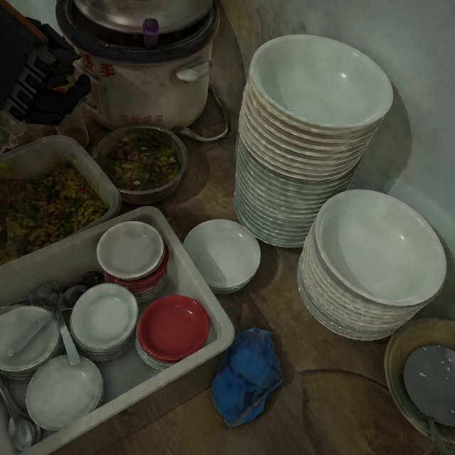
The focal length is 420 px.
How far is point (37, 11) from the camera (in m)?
1.04
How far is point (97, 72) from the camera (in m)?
0.72
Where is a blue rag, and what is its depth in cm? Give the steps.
Pixel: (250, 385)
Edges: (221, 414), (271, 339)
Size in pixels = √((271 − 221)² + (414 − 339)²) = 90 px
Physical size ≈ 12.2 cm
Distance = focal length × physical size ÷ size in pixels = 420 × 12.2 ÷ 90 = 56.9 cm
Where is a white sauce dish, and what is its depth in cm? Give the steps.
Pixel: (132, 239)
Edges: (96, 249), (163, 249)
Size in pixels = 163 − 96 = 67 px
Physical size ≈ 9.5 cm
Distance = focal length × physical size ÷ size in pixels = 420 × 9.5 ÷ 67 = 59.6 cm
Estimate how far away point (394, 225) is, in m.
0.59
